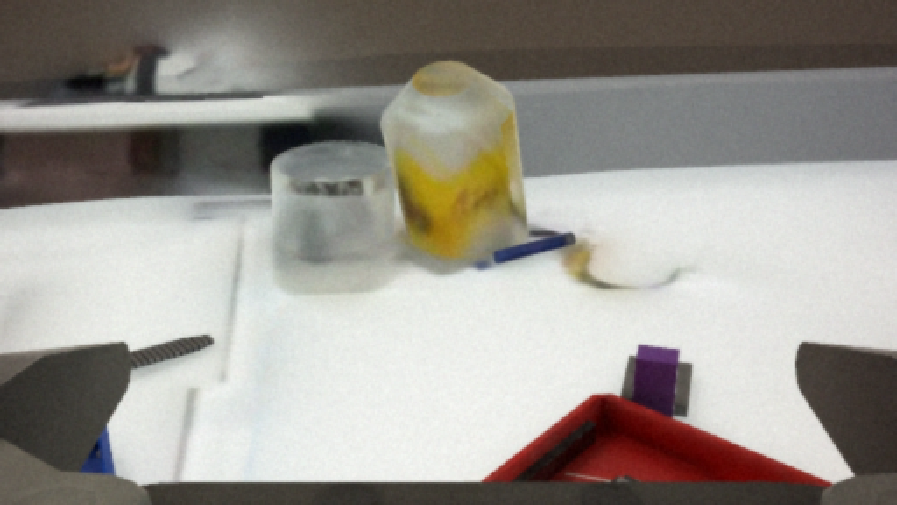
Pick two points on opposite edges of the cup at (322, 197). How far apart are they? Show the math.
Physical size ~ 6.7 cm
Opposite edges: (271, 200), (395, 195)
Size in pixels = sqrt((395 - 271)**2 + (200 - 195)**2) = 124 px
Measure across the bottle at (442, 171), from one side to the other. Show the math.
Physical size ~ 6.6 cm
Opposite edges: (394, 177), (520, 162)
Size in pixels = sqrt((520 - 394)**2 + (177 - 162)**2) = 127 px
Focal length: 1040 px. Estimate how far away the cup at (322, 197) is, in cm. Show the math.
Depth = focal length * physical size / size in pixels = 1040 * 6.7 / 124 = 56.2 cm
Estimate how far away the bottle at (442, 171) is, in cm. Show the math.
Depth = focal length * physical size / size in pixels = 1040 * 6.6 / 127 = 54.0 cm
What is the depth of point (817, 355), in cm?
15.3
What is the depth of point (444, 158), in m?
0.52
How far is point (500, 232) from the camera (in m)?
0.55
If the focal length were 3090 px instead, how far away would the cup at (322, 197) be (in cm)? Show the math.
Depth = focal length * physical size / size in pixels = 3090 * 6.7 / 124 = 167.0 cm
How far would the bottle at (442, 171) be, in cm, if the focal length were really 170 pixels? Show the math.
Depth = focal length * physical size / size in pixels = 170 * 6.6 / 127 = 8.8 cm
